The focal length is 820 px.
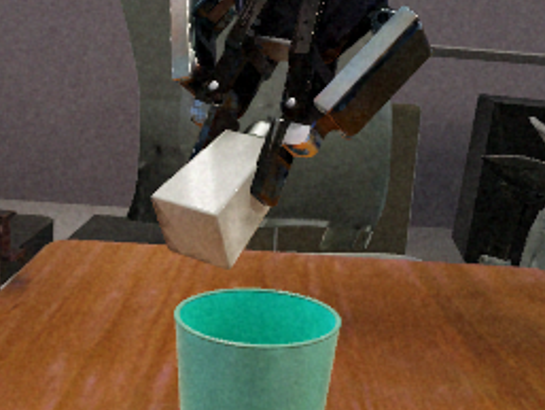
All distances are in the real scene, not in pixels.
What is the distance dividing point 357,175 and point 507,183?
56.9 cm

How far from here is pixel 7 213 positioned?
46.0 cm

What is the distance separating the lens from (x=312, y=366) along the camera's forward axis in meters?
0.226

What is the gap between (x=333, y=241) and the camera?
61.05 inches

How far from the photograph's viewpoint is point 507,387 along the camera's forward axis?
362 mm

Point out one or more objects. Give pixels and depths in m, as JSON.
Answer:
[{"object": "block", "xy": [202, 226], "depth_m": 0.357}]

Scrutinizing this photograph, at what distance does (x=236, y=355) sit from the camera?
21.9 cm

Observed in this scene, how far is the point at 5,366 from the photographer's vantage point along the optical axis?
0.355 metres

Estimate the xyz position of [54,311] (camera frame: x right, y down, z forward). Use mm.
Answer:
(-112, 55, 424)

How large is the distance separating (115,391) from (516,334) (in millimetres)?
217

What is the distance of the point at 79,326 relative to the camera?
406 millimetres

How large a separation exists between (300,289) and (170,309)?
0.084m

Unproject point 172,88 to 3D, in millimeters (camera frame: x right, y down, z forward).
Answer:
(-180, -212, 1511)

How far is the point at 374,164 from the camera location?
1.496 m
